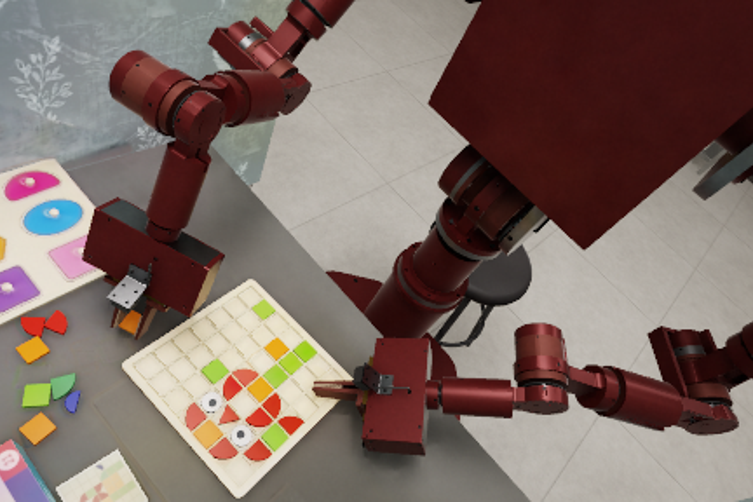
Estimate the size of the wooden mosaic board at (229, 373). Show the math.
True span ≈ 22.2 cm
Opposite edges: (181, 324), (297, 442)
Span in the image = √((297 - 181)² + (442 - 324)²) = 165 px
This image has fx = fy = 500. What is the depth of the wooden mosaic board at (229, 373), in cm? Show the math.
Distance from the camera = focal length · true span / span in the image = 500 · 22.2 / 165 = 67.3 cm
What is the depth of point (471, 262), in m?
0.81
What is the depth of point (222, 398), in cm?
63.8
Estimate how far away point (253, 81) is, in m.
0.60
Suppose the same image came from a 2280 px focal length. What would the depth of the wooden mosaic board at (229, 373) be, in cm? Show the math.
Distance from the camera = focal length · true span / span in the image = 2280 · 22.2 / 165 = 306.8 cm
